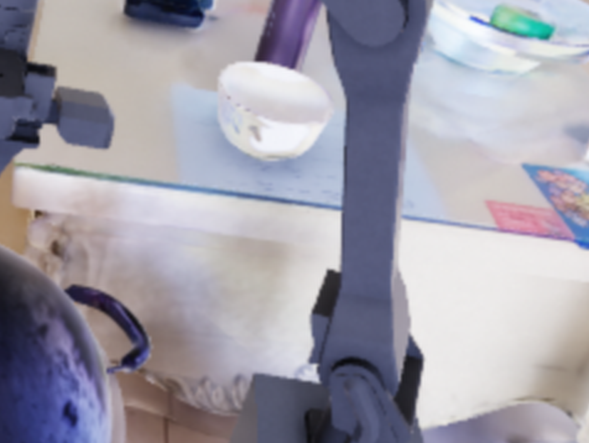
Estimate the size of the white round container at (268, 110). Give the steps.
Real size ≈ 12.7 cm
Opposite edges: (218, 111), (333, 111)
Size in pixels = 333 - 218 = 115 px
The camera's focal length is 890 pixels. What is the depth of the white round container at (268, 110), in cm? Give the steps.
Depth = focal length · real size / size in pixels = 890 · 12.7 / 115 = 98.3 cm
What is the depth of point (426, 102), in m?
1.190
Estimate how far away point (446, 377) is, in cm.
113.9
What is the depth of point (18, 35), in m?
0.578
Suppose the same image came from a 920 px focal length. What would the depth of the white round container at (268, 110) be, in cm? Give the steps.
Depth = focal length · real size / size in pixels = 920 · 12.7 / 115 = 101.6 cm
